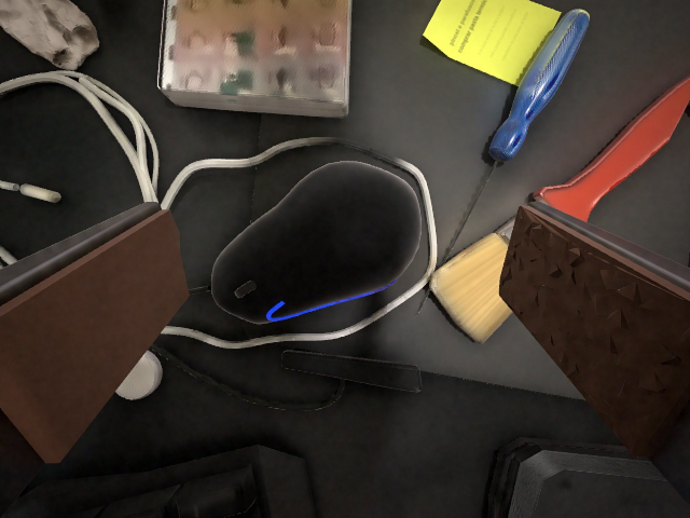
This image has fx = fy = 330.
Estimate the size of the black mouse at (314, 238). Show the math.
Real span: about 10.8 cm
Opposite edges: (212, 268), (419, 208)
Span in pixels = sqrt((419 - 212)^2 + (268 - 208)^2) = 216 px
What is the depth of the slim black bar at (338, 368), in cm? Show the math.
Real span: about 7.7 cm
Opposite edges: (281, 361), (421, 378)
Span in pixels = sqrt((421 - 281)^2 + (378 - 361)^2) = 141 px
Depth = focal length * real span / span in pixels = 330 * 7.7 / 141 = 18.0 cm
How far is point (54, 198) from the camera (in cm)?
19.9
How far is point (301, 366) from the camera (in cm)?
18.2
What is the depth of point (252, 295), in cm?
15.9
